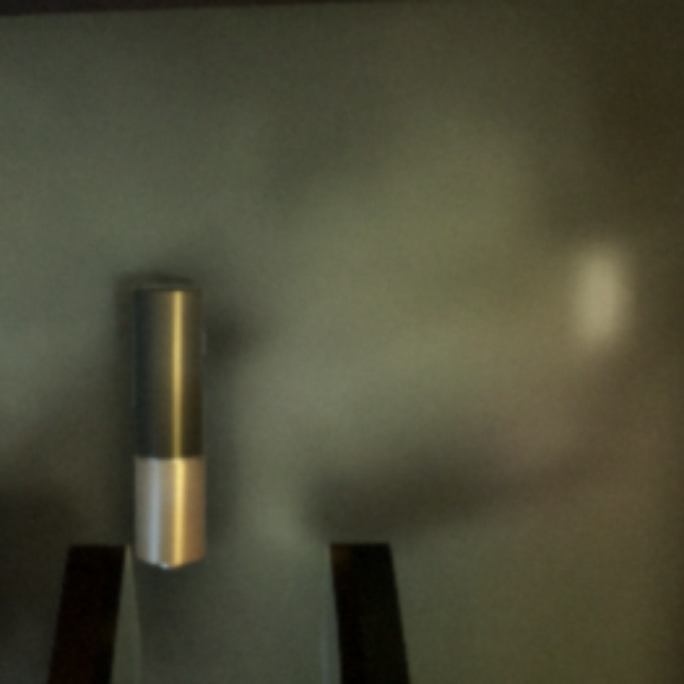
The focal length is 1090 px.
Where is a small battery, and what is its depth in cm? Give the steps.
Position in the image: (178, 503)
Endpoints: (169, 283), (169, 566)
Size in pixels = 566 - 283 = 283 px
Real size ≈ 4.4 cm
Depth = focal length × real size / size in pixels = 1090 × 4.4 / 283 = 16.9 cm
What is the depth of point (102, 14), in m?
0.163
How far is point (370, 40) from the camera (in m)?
0.161
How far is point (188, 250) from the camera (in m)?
0.169
